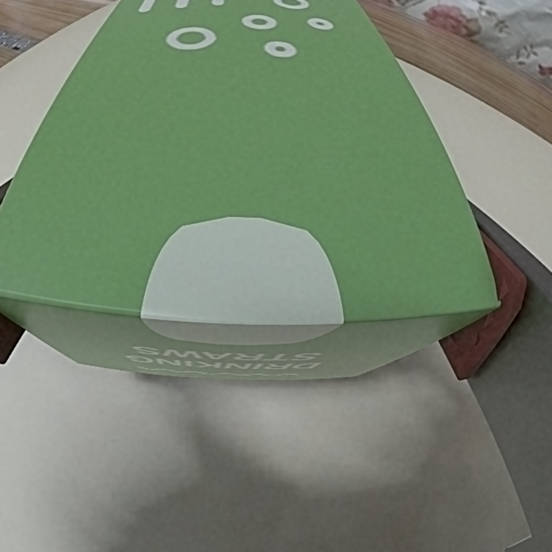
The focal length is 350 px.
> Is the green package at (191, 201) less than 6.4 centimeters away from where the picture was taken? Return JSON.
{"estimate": true}
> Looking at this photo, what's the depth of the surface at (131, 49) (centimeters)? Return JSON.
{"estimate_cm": 5.9}
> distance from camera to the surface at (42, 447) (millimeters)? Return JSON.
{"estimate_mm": 87}
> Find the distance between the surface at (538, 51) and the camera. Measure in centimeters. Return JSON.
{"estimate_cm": 23.4}
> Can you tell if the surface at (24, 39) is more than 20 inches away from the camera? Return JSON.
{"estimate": false}
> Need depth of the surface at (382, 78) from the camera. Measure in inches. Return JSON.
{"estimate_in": 2.5}
